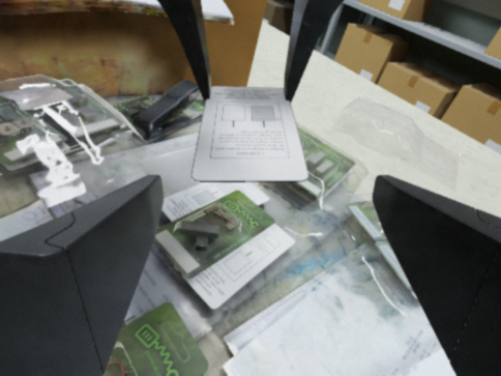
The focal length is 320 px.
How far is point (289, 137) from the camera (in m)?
0.174
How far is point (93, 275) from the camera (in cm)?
6.8
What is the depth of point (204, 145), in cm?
16.4
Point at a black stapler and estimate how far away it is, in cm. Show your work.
Location: (154, 116)
Edges: (160, 99), (180, 129)
Size in pixels = √((180 − 160)² + (129 − 99)²) = 36 px
Actual size ≈ 4.5 cm
Distance from the camera = focal length × actual size ÷ size in pixels = 320 × 4.5 ÷ 36 = 40.0 cm
